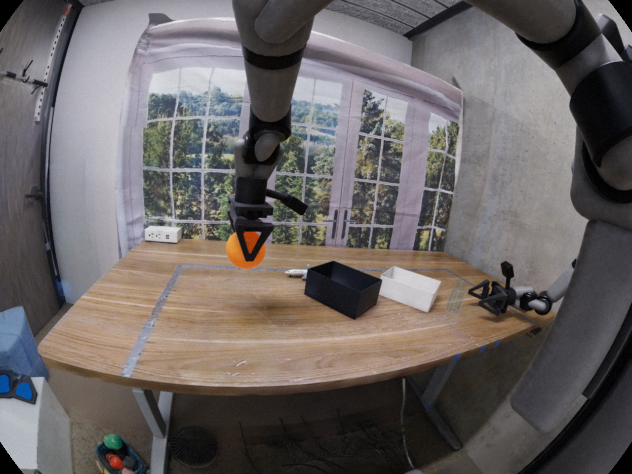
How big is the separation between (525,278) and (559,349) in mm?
866

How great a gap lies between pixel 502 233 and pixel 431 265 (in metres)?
0.383

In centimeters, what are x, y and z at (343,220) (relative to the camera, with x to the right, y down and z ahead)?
(12.1, -7.2, 111.9)

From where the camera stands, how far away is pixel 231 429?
3.157 feet

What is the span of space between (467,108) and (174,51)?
1.455 meters

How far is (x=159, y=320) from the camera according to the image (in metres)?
0.448

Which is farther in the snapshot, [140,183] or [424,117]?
[424,117]

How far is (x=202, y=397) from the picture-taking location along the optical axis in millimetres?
1115

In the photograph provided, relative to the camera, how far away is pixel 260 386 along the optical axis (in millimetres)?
351

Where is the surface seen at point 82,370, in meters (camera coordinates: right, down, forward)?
(-0.385, 0.220, 0.263)

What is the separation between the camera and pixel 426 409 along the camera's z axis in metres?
1.181

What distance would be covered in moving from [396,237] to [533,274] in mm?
677

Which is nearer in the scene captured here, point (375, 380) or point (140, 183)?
point (375, 380)

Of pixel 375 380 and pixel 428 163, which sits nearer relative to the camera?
pixel 375 380

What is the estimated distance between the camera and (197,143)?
2.795ft

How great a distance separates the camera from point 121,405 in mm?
870

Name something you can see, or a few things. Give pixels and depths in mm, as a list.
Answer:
- fan (187, 443): 755 mm
- white power outlet box (171, 232): 863 mm
- salt shaker (460, 286): 629 mm
- black box (341, 295): 595 mm

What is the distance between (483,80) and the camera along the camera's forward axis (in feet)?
3.332
